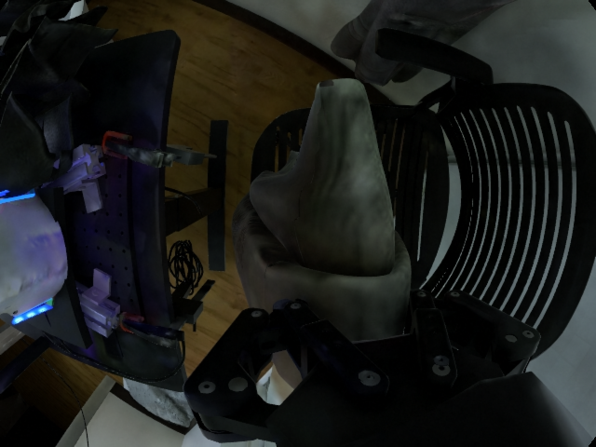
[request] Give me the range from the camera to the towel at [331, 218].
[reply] approx. 12.7 centimeters
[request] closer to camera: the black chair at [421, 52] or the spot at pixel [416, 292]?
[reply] the spot at pixel [416, 292]
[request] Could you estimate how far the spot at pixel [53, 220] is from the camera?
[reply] approx. 21.0 centimeters
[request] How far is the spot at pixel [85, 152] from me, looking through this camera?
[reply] approx. 22.0 centimeters
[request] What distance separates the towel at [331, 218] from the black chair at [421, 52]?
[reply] approx. 33.7 centimeters
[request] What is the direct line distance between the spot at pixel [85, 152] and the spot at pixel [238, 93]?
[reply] approx. 85.6 centimeters
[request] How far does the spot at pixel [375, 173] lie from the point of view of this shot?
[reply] approx. 12.3 centimeters
